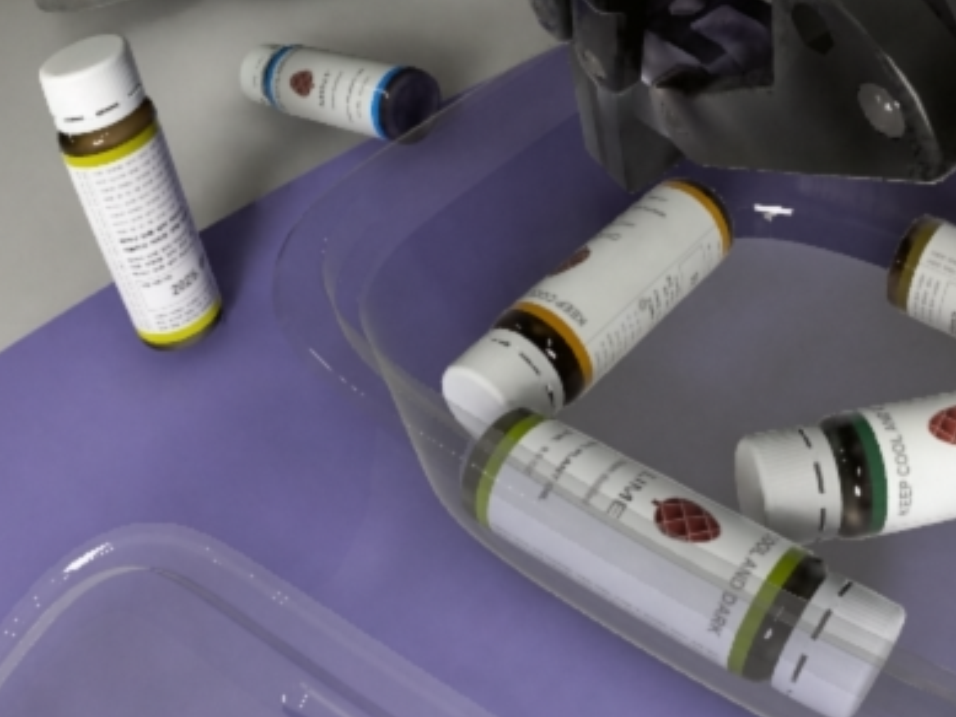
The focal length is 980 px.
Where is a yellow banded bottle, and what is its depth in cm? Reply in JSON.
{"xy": [136, 190], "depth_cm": 19.8}
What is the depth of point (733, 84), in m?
0.109
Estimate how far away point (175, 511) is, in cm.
19.7
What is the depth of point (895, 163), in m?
0.087
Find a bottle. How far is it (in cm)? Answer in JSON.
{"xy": [630, 300], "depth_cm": 20.2}
